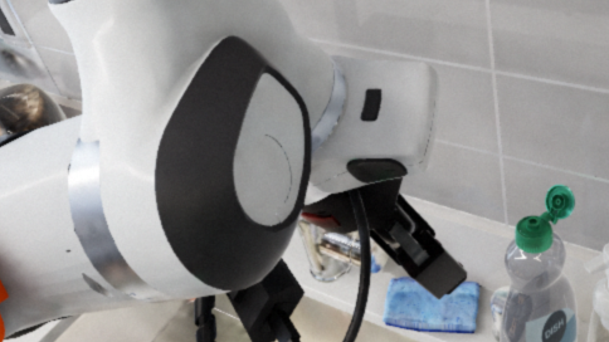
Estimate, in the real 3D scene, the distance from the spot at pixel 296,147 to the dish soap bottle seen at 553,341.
Approx. 47.7 centimeters.
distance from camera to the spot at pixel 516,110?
Approx. 68.4 centimeters.
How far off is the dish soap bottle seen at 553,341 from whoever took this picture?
Approx. 70.5 centimeters.
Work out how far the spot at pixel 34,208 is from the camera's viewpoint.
Approx. 32.4 centimeters.
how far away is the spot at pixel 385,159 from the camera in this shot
Approx. 38.7 centimeters.
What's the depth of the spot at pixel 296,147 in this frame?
Approx. 33.5 centimeters.
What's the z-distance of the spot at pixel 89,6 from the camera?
Approx. 31.4 centimeters.
